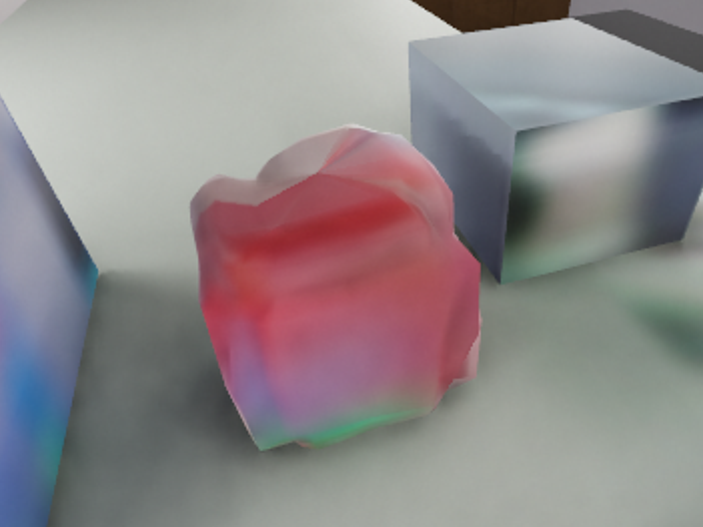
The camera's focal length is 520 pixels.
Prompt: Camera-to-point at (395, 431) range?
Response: Seen from the camera, the point at (395, 431) lies at a depth of 7.6 inches.

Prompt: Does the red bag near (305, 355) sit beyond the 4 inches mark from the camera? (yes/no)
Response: Yes

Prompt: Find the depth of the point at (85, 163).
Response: The depth at the point at (85, 163) is 16.6 inches.

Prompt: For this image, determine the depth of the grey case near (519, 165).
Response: The grey case near (519, 165) appears at a camera distance of 8.5 inches.

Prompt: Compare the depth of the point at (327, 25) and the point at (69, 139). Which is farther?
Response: Of the point at (327, 25) and the point at (69, 139), the one with the larger depth is the point at (327, 25).

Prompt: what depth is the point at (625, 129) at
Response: The camera's distance to the point at (625, 129) comes out to 8.6 inches.

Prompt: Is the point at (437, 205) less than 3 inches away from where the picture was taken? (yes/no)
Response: No

